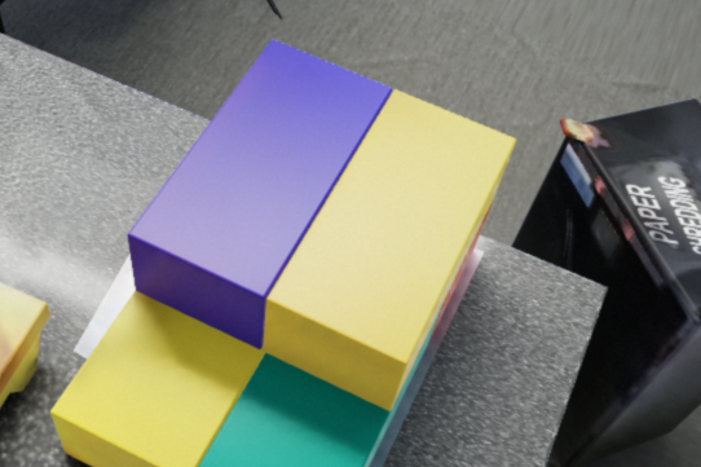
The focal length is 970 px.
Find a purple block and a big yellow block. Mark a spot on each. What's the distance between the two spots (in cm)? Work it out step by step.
Purple block: at (278, 110), depth ≈ 64.0 cm
Big yellow block: at (406, 192), depth ≈ 61.1 cm
Difference in the image plane ≈ 9.9 cm
Depth difference = 64.0 − 61.1 = 2.9 cm
Distance = √(difference in the image plane² + depth difference²) = √(9.9² + 2.9²) = 10.3 cm
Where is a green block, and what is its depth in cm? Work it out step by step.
Pixel: (282, 463)
Edge pixels: (249, 379), (380, 444)
Apparent size = √((380 − 249)² + (444 − 379)²) = 146 px
True size ≈ 9.0 cm
Depth = focal length × true size / apparent size = 970 × 9.0 / 146 = 59.8 cm
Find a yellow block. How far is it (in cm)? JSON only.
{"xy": [172, 418], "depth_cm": 58.7}
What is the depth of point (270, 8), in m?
2.120
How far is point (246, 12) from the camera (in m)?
2.107
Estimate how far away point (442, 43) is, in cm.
210.0
